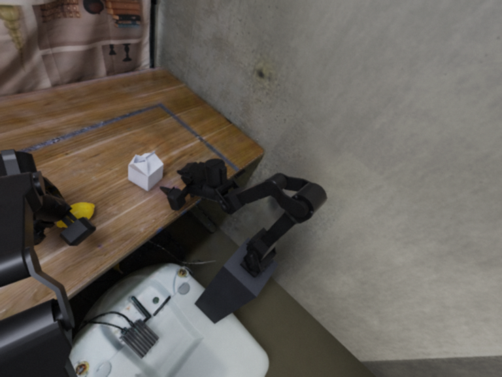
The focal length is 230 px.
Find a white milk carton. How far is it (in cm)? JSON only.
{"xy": [144, 164], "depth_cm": 70.6}
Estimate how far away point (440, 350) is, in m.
1.115
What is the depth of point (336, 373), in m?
1.467
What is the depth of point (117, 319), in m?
1.052
